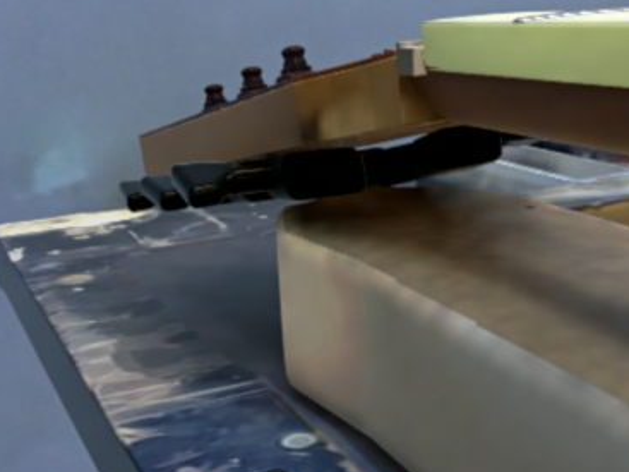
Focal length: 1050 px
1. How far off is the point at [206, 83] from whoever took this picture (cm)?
Estimated at 71.9 centimeters.
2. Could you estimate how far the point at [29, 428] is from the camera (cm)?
The point at [29, 428] sits about 72.5 centimeters away.
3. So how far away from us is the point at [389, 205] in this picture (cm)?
Around 26.4 centimeters.
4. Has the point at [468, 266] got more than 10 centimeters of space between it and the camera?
yes
